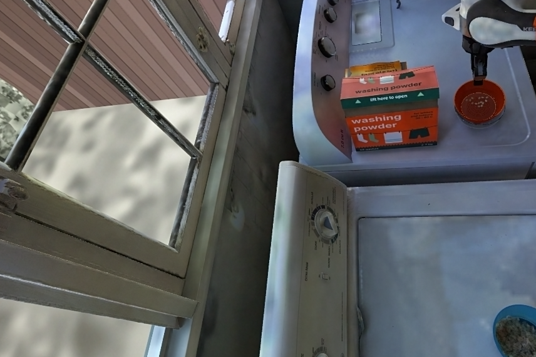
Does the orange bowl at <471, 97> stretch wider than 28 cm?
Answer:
No
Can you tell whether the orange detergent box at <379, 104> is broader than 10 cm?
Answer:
Yes
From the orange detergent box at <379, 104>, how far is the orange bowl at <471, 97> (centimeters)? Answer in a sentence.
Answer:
The real-world distance between the orange detergent box at <379, 104> and the orange bowl at <471, 97> is approximately 31.4 cm.
